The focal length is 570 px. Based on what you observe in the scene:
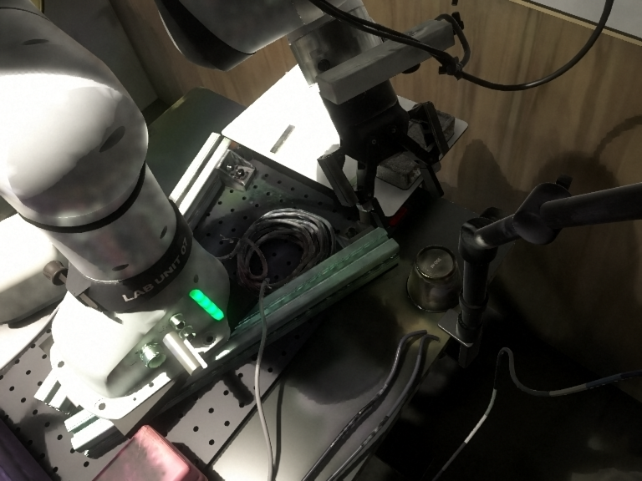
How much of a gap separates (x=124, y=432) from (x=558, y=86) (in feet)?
2.453

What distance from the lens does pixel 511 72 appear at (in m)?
0.882

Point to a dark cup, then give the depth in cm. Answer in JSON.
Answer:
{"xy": [443, 291], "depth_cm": 65.9}

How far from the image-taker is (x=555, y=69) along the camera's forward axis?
0.823 m

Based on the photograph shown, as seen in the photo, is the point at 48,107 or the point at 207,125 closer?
the point at 48,107

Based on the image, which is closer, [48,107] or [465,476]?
[48,107]

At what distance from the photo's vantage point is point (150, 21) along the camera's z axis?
5.516 feet

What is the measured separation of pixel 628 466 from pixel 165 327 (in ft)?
3.715

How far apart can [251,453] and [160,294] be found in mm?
206

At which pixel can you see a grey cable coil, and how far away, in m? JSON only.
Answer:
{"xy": [247, 277], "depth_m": 0.715}

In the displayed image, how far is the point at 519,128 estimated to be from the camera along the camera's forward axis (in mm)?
955

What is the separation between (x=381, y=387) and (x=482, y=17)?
0.570m

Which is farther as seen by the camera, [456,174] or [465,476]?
[465,476]

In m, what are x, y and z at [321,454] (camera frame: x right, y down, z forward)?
(0.000, 0.232, 0.612)

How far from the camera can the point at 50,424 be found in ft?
2.179

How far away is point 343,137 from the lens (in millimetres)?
606

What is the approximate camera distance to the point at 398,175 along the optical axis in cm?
71.7

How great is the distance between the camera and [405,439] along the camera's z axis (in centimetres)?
125.2

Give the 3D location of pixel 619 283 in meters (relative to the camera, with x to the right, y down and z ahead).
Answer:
(0.560, 0.081, 1.063)

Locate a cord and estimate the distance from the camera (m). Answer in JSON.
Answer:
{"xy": [340, 434], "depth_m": 0.608}
